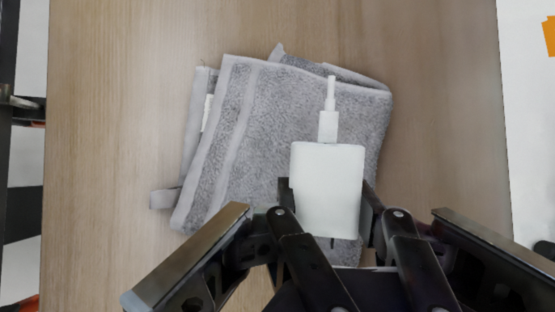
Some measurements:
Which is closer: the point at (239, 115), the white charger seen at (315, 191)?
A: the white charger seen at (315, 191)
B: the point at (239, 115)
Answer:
A
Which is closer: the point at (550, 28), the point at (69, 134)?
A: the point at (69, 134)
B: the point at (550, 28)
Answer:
A
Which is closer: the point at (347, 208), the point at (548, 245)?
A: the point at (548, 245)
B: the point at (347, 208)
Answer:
B
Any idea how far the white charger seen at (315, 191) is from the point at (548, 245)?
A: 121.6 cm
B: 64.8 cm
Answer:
A
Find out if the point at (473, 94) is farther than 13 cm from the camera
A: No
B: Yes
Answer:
B
